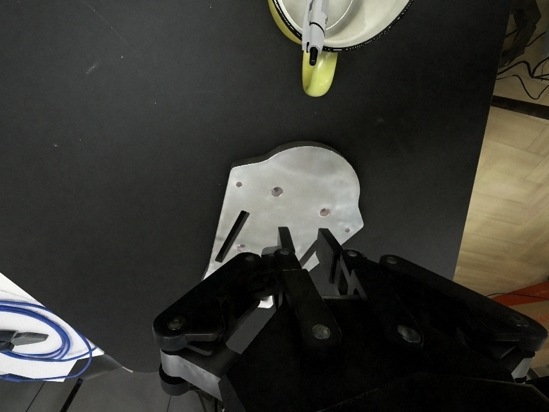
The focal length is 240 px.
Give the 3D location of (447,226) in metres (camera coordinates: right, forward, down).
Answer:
(0.256, 0.363, 0.030)

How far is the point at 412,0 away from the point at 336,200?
0.633 ft

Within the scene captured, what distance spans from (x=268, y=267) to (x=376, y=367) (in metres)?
0.065

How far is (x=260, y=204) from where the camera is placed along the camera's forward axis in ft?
0.966

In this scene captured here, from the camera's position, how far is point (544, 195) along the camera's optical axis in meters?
1.291

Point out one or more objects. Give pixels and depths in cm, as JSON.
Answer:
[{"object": "white pen", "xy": [318, 28], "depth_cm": 13.9}, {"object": "pliers", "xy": [1, 342], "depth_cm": 44.6}]

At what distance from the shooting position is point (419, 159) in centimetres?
30.0

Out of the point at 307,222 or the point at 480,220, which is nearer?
the point at 307,222

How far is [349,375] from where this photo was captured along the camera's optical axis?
6.5 cm

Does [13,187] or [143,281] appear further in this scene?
[143,281]

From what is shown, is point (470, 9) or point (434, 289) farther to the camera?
point (470, 9)

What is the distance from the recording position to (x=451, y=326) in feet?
0.361

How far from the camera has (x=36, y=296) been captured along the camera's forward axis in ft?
1.249

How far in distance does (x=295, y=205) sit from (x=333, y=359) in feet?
0.768

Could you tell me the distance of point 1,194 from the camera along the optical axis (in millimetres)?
281

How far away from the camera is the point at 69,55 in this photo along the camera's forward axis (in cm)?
21.4

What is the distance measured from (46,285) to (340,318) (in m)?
0.490

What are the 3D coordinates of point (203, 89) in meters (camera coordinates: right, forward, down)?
(-0.072, 0.239, -0.118)
